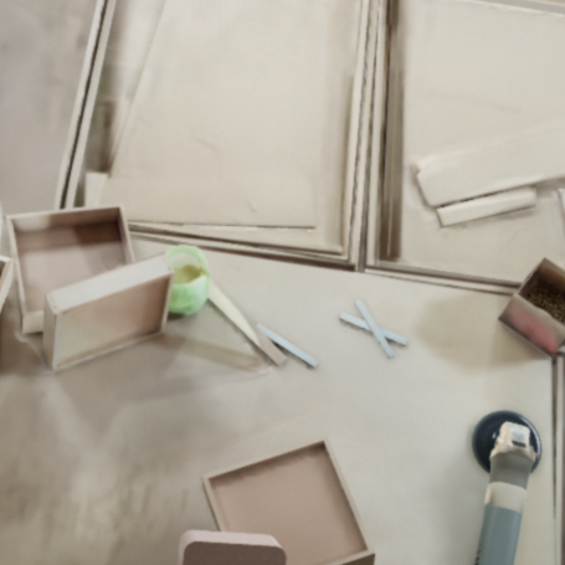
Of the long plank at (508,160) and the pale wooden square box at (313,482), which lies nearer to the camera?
the pale wooden square box

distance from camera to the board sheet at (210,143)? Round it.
~2.6 meters

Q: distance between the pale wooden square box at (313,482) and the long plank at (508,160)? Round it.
~0.9 meters

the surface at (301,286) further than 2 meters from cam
yes

